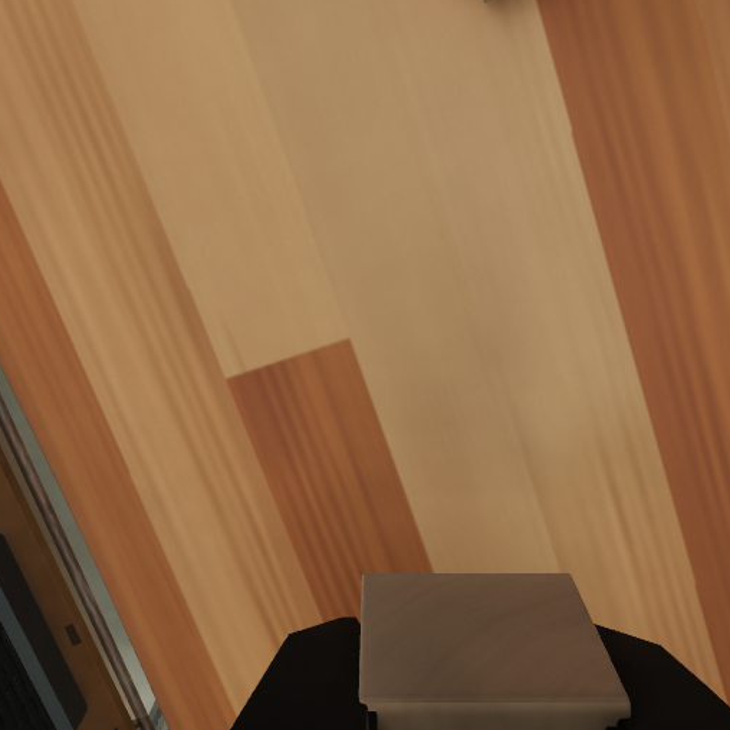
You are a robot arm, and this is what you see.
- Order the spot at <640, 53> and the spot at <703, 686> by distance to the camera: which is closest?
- The spot at <703, 686>
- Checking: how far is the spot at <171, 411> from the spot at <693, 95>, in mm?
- 133 millimetres
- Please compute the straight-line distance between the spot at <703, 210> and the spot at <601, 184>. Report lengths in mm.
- 23 millimetres
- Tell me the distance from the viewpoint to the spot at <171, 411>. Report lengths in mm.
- 193 millimetres
